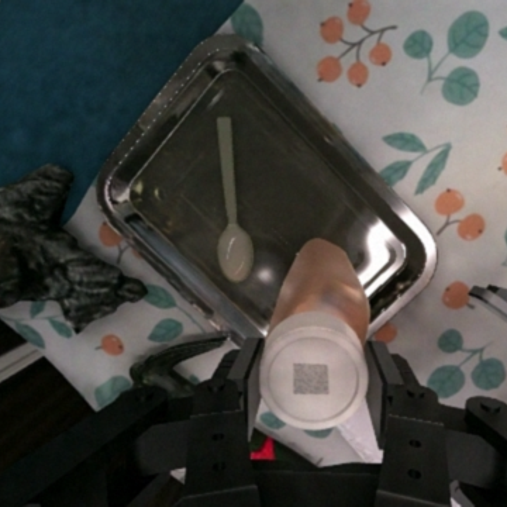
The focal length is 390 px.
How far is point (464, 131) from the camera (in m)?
0.32
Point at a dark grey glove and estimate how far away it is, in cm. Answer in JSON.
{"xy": [27, 248], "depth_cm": 32.3}
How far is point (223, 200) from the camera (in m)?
0.34
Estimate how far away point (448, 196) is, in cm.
33.1
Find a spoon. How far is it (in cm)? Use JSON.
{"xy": [241, 254], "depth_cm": 33.9}
